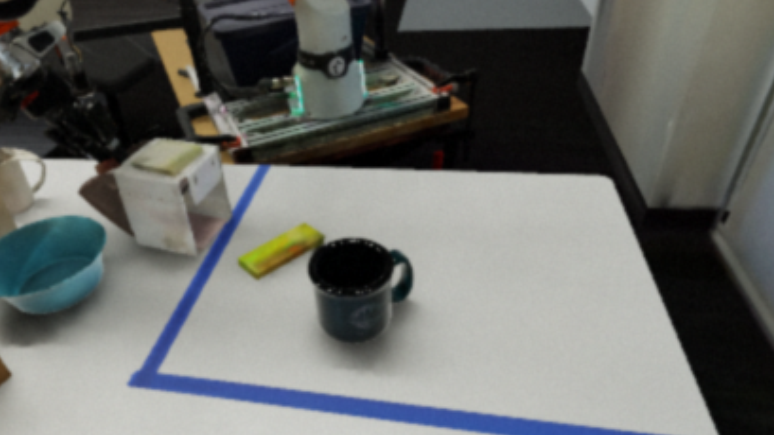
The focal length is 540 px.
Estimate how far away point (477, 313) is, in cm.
69.0
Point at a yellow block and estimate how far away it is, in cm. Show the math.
Pixel: (303, 233)
Edge pixels: (245, 270), (318, 230)
Size in pixels = sqrt((318 - 245)^2 + (270 - 230)^2) = 83 px
Actual size: about 13.2 cm
Depth = focal length * actual size / size in pixels = 540 * 13.2 / 83 = 85.9 cm
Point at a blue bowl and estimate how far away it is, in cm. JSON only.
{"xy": [72, 261], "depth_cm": 84.5}
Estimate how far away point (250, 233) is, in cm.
87.0
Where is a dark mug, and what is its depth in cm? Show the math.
Pixel: (345, 267)
Edge pixels: (361, 238), (361, 341)
Size in pixels = 341 - 238 = 103 px
Actual size: about 12.8 cm
Depth = focal length * actual size / size in pixels = 540 * 12.8 / 103 = 67.1 cm
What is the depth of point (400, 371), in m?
0.627
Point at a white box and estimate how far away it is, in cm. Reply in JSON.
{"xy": [175, 212], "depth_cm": 78.5}
